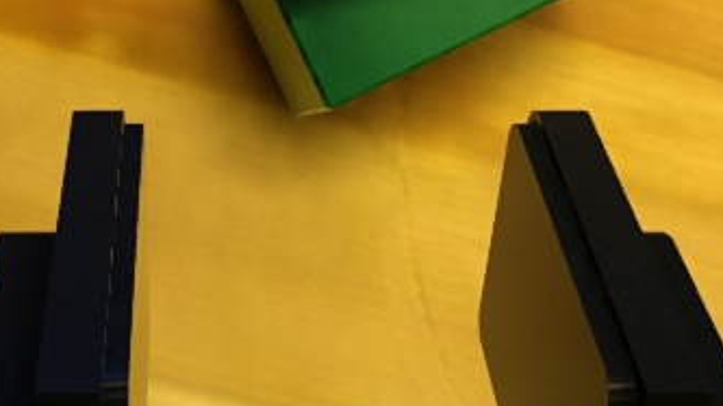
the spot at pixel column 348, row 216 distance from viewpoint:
12.3 in
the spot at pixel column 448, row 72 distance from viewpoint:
12.6 in
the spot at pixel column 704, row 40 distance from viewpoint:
13.2 in
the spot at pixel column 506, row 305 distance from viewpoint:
5.3 in
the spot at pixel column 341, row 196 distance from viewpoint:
12.3 in
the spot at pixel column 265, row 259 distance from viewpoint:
12.2 in
